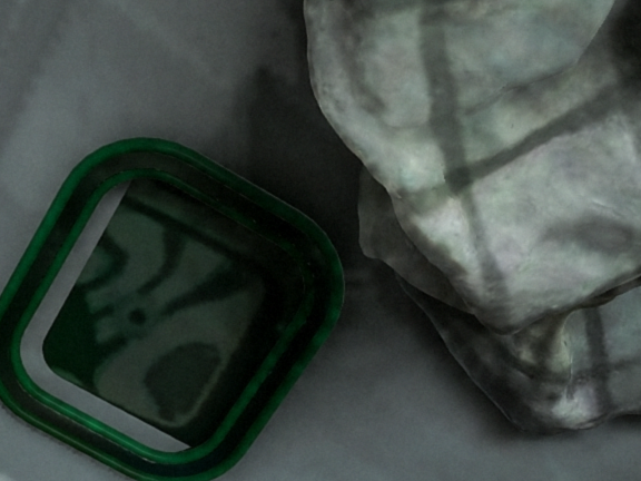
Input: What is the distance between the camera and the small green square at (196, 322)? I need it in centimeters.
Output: Around 30.3 cm
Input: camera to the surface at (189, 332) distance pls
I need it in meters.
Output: Around 0.304 m
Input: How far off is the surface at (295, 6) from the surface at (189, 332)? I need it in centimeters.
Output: Around 8.9 cm
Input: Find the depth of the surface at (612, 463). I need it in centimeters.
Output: Around 32.3 cm
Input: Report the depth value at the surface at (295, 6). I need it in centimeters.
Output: Around 27.5 cm
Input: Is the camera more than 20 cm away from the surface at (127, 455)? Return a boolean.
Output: True
